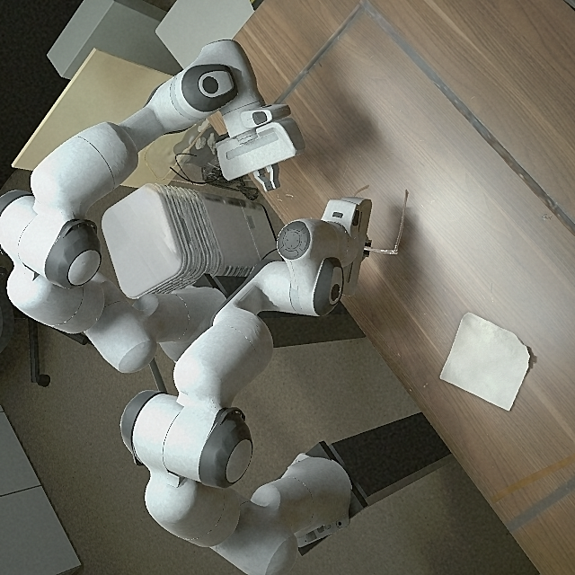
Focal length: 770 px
Less than 10ft from the camera: is that where the white paper at column 498, row 353 is?
1) Yes 2) No
Answer: 1)
Let me check the distance from point column 291, row 49 to point column 417, row 518.
1) 5.2ft 2) 2.6ft 3) 1.3ft 4) 10.3ft
Answer: 1)
Where along the depth axis is point column 417, row 518, counting from the camera?
1) 0.8ft 2) 8.3ft 3) 3.9ft 4) 1.8ft
Answer: 2)
What is the distance between the camera and point column 370, row 95?
1) 5.5ft 2) 10.2ft
Answer: 1)
If you stretched a string from point column 145, row 241 straight to the white paper at column 498, row 353, how long would it be?
1) 4.1ft 2) 1.9ft
Answer: 1)
which one closer to camera, point column 145, row 241 or point column 270, row 202?
1) point column 270, row 202 2) point column 145, row 241
Answer: 1)
How far off is point column 291, row 49 from whoever took this picture?
1) 9.0ft 2) 5.9ft
Answer: 2)
Of point column 282, row 466 and point column 505, row 15, which lies nearer to the camera?
1) point column 505, row 15 2) point column 282, row 466
Answer: 1)
